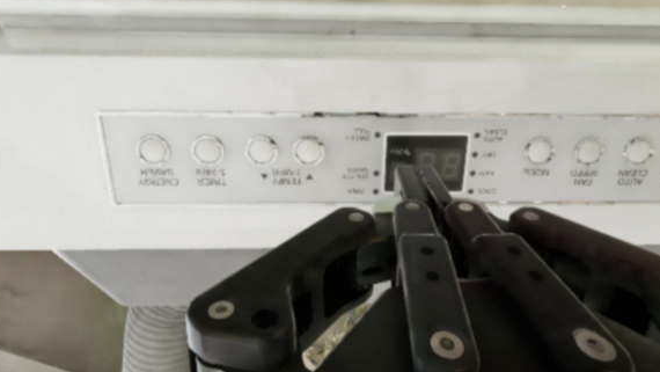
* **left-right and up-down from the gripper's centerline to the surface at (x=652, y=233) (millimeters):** right 137, then down 43
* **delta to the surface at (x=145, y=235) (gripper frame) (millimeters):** left 131, then down 37, then forward 25
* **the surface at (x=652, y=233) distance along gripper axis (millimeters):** 28
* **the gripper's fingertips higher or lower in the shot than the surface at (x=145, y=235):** higher
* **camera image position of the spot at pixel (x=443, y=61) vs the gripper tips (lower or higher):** higher
